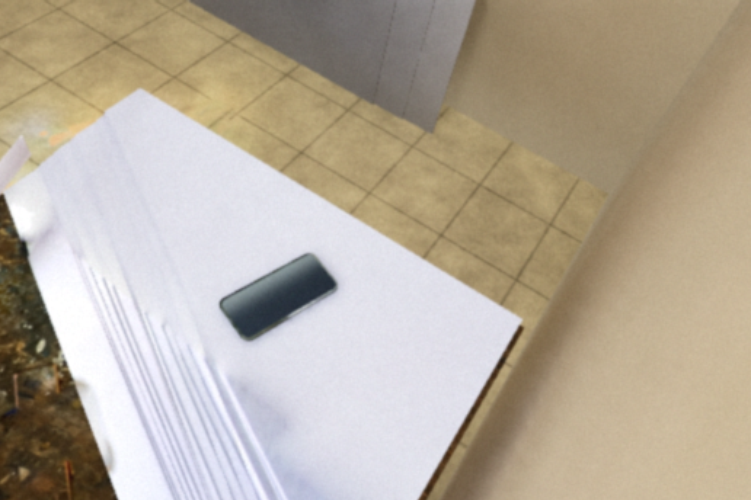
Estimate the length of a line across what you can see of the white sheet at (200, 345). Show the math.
Real span ≈ 71.6 cm
Endpoints: (19, 235), (427, 483)
Span in pixels = sqrt((427 - 19)^2 + (483 - 235)^2) = 477 px
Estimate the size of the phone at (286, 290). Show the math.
Real span ≈ 16.8 cm
Endpoints: (230, 323), (325, 268)
Span in pixels = sqrt((325 - 230)^2 + (323 - 268)^2) = 110 px
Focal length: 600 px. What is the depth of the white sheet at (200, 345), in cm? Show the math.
Depth = focal length * real span / span in pixels = 600 * 71.6 / 477 = 90.1 cm
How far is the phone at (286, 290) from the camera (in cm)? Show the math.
Depth = focal length * real span / span in pixels = 600 * 16.8 / 110 = 91.6 cm
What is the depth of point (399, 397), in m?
0.858
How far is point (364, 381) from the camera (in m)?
0.863
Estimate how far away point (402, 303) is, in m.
0.946
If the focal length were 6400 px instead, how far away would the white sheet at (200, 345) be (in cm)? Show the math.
Depth = focal length * real span / span in pixels = 6400 * 71.6 / 477 = 960.7 cm
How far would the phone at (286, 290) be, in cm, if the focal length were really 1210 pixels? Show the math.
Depth = focal length * real span / span in pixels = 1210 * 16.8 / 110 = 184.8 cm
